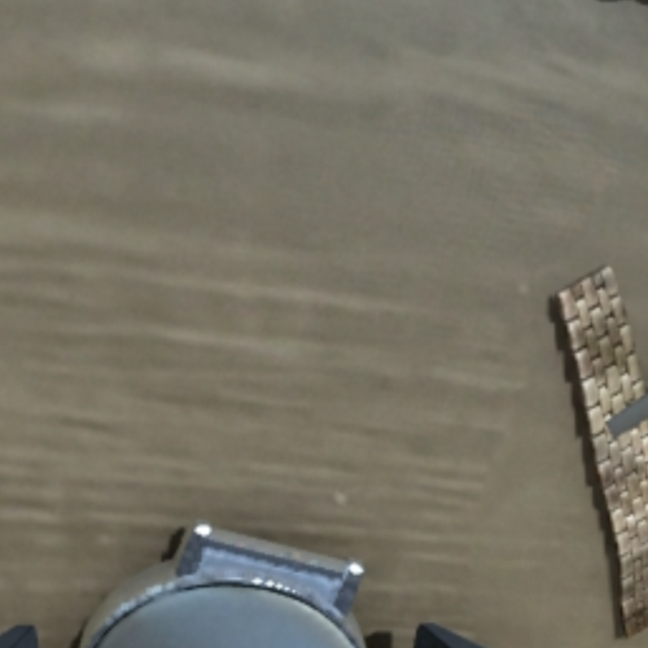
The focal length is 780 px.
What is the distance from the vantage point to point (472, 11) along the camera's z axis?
0.10 m

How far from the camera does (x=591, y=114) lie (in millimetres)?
107

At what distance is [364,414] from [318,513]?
17 mm

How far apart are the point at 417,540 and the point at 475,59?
0.07 meters

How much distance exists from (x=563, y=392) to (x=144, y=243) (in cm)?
6.6

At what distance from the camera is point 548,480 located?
0.391 feet

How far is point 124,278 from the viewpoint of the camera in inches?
4.04

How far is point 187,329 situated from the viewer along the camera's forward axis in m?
0.10

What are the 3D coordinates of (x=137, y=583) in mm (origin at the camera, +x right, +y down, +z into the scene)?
(-27, 38, 106)

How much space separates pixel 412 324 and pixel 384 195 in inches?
0.73

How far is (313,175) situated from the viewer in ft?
0.34

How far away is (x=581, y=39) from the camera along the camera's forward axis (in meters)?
0.10

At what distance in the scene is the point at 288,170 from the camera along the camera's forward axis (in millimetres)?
103

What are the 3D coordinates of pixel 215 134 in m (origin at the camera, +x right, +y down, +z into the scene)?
(-0.014, -0.025, 0.101)

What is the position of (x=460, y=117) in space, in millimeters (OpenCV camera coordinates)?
(19, -29, 105)

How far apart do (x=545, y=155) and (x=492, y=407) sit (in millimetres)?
38

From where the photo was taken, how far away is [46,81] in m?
0.10
